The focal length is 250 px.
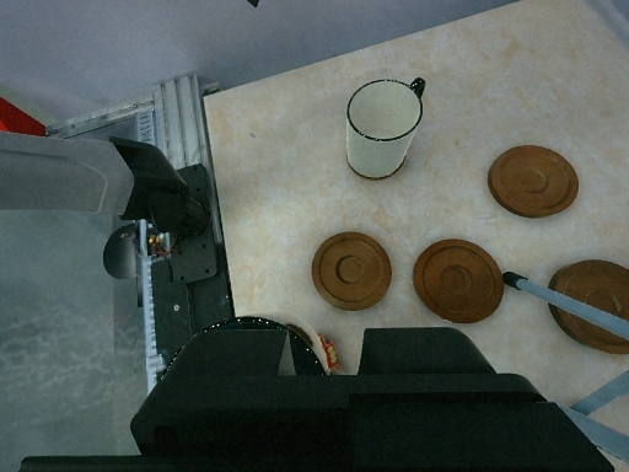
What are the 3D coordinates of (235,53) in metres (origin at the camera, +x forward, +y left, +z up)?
(0.478, 0.154, 0.355)

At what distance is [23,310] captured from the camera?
399 millimetres

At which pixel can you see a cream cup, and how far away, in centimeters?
(370, 107), 34.5 centimeters

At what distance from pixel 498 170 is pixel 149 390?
582 millimetres

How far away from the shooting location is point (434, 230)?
355mm

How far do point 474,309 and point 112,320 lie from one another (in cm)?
52.2

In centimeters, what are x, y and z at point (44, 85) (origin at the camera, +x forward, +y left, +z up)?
(44.9, 49.4, 27.6)

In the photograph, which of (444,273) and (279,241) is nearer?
(444,273)

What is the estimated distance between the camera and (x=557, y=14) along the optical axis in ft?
1.412

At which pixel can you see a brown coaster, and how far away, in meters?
(351, 271), 0.346 meters

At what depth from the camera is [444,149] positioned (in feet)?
1.269

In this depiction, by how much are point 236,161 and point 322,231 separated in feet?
0.649

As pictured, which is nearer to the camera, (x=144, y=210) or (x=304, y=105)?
(x=144, y=210)

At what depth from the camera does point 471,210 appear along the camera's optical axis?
0.357 m

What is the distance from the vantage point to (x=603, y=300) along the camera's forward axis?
302 mm

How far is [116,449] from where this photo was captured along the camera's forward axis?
1.082ft

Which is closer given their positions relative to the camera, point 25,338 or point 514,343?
point 514,343

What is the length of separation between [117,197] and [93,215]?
0.265 metres

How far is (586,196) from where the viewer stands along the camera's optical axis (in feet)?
1.129
